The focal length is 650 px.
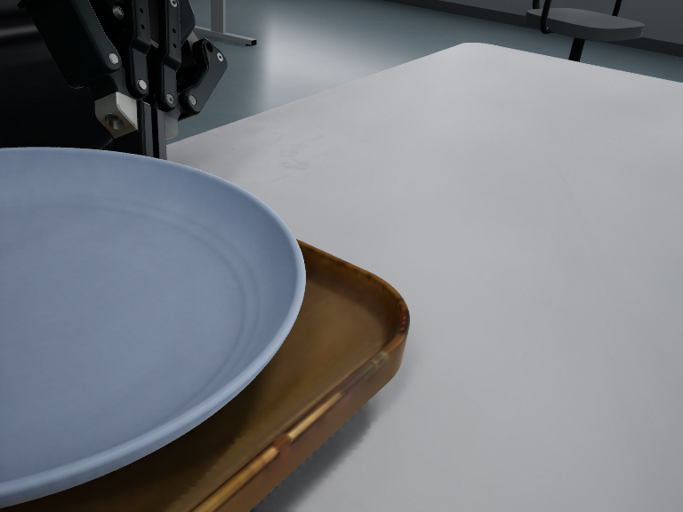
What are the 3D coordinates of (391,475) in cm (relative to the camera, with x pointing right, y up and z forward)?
(1.8, -7.6, 22.5)

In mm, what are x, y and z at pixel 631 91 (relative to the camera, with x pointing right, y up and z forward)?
(334, 190, 742)

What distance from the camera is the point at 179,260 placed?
261mm

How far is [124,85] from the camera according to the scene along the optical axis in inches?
12.49

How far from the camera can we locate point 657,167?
524 mm

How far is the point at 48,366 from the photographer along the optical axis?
20.1 cm

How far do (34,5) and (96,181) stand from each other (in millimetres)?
87

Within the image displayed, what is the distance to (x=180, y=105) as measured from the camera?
354 mm

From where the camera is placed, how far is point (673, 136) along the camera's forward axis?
60.2 centimetres

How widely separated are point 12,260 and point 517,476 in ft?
0.677

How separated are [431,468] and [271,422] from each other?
66mm

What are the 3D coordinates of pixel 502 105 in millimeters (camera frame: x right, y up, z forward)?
(161, 150, 644)

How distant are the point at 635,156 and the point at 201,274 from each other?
428mm

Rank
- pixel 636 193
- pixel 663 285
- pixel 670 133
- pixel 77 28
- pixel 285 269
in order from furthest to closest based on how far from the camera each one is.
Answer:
1. pixel 670 133
2. pixel 636 193
3. pixel 663 285
4. pixel 77 28
5. pixel 285 269

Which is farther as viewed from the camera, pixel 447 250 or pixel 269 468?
pixel 447 250

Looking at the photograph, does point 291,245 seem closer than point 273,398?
No

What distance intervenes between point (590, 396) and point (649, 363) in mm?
44

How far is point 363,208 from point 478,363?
0.155 m

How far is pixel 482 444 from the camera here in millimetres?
241

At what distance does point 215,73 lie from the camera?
1.249 feet

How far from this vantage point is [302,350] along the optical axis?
230 millimetres

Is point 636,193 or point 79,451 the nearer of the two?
point 79,451

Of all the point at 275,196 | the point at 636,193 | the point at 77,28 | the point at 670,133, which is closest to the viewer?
the point at 77,28
